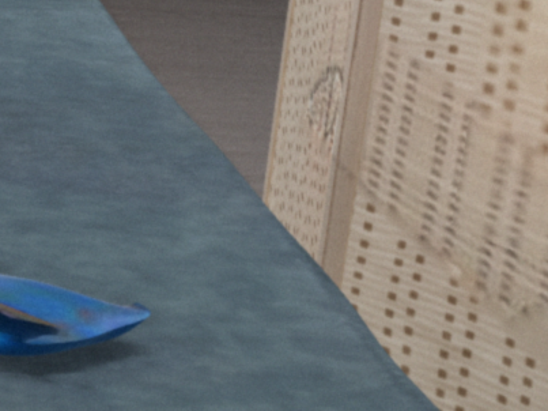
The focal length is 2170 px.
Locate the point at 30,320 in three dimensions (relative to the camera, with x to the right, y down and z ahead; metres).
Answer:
(-0.092, 0.043, 0.820)

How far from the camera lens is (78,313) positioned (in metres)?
0.839

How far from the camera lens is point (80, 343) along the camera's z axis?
0.832 meters

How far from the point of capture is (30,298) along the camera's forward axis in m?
0.840

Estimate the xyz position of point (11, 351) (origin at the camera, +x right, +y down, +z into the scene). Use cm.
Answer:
(-10.0, 5.6, 82.5)

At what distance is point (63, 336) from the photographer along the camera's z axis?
32.45 inches

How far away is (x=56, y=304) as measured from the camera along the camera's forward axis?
841 mm

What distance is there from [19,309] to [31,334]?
1.4 cm

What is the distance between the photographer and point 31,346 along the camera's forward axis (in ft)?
2.691

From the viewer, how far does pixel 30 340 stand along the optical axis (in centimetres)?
81.8

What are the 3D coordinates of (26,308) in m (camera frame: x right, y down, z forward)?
(-0.095, 0.039, 0.832)

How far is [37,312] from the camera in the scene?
0.832 metres

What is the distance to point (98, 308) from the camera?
846 millimetres
